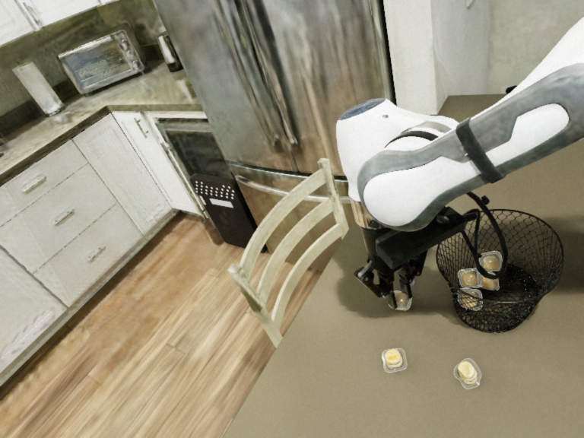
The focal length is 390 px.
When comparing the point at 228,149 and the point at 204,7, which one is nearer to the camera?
the point at 204,7

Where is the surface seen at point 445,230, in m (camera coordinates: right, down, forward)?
(0.214, 0.015, 0.541)

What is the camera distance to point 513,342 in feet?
1.98

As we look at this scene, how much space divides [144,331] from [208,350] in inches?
18.08

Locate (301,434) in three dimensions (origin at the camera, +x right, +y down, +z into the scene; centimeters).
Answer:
(1.5, 33.1, 59.6)

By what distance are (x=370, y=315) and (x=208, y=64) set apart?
1133 mm

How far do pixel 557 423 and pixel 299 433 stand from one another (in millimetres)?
355

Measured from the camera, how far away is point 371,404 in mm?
598

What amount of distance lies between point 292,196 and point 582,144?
69.3cm

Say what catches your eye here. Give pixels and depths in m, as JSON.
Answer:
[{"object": "black wire mesh basket", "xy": [550, 287], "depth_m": 0.551}, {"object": "drawer", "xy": [25, 191], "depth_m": 1.948}, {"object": "wooden chair", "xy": [255, 302], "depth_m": 0.915}]

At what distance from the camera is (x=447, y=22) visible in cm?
110.3

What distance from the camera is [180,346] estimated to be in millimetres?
1969

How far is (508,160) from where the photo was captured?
0.35m

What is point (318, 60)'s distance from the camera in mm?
1172

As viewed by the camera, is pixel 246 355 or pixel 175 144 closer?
pixel 246 355

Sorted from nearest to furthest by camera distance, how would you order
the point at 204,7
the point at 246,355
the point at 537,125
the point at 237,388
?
the point at 537,125 < the point at 204,7 < the point at 237,388 < the point at 246,355

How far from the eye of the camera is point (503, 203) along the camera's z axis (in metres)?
0.82

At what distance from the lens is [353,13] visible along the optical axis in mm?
1033
